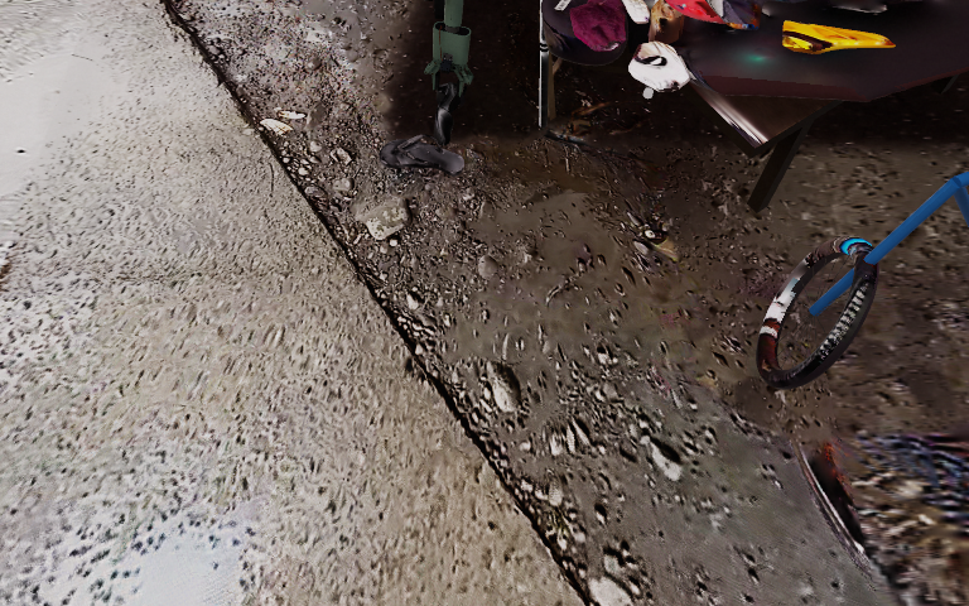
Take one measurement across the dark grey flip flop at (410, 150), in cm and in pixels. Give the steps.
Actual span ~ 22.8 cm
Endpoints: (382, 147), (462, 158)
Span in pixels = sqrt((462 - 382)**2 + (158 - 147)**2) = 81 px
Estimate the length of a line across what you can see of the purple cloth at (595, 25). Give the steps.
Actual span ~ 11.7 cm
Endpoints: (572, 25), (624, 25)
Span in pixels = 624 - 572 = 52 px
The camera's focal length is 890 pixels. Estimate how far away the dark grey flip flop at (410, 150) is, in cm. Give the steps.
Depth = focal length * actual span / span in pixels = 890 * 22.8 / 81 = 250.5 cm
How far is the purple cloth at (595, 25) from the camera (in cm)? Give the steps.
Depth = focal length * actual span / span in pixels = 890 * 11.7 / 52 = 200.2 cm
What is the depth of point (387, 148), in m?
2.489
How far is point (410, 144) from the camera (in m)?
2.499
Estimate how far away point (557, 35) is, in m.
2.072
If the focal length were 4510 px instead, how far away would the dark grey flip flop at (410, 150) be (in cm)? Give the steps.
Depth = focal length * actual span / span in pixels = 4510 * 22.8 / 81 = 1269.5 cm
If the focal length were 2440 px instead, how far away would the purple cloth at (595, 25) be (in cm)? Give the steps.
Depth = focal length * actual span / span in pixels = 2440 * 11.7 / 52 = 549.0 cm
